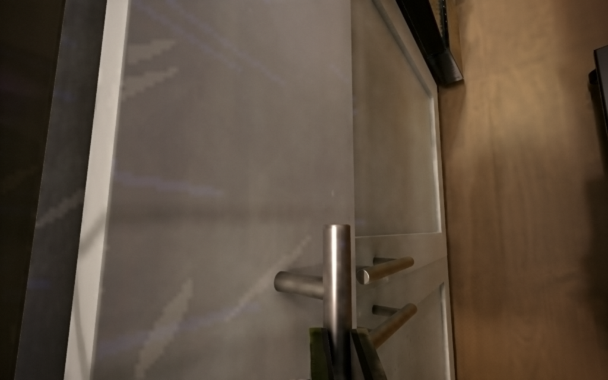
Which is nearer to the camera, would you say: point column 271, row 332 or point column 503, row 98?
point column 271, row 332
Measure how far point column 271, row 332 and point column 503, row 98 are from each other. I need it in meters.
0.896 m
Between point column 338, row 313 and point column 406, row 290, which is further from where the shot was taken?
point column 406, row 290
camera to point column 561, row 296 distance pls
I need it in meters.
0.639 m
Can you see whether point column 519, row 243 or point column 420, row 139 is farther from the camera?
point column 519, row 243
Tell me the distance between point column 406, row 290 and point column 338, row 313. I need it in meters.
0.340 m
